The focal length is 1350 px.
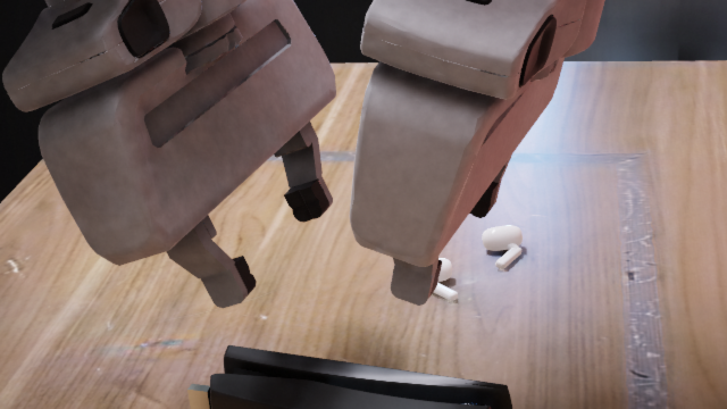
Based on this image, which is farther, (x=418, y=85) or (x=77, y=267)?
(x=77, y=267)

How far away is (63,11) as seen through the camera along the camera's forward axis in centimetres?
60.3

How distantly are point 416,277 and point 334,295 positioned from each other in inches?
9.63

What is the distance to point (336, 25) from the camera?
8.008ft

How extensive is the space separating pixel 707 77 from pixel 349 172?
0.34 m

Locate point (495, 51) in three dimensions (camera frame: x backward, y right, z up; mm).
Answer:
(-502, 49, 57)

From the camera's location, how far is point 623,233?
88.8 cm

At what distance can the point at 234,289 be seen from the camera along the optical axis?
0.63 m

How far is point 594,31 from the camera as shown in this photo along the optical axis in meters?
0.57

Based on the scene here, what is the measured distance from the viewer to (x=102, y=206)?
0.58m

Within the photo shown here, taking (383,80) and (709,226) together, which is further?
(709,226)

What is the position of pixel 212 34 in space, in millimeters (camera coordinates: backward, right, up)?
(-625, -70, 79)

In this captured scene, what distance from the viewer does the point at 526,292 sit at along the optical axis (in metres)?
0.82

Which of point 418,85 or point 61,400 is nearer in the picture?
point 418,85

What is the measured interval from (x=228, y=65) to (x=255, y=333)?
20.6cm

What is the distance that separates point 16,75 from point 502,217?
42.5 cm

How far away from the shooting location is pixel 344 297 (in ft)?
2.74
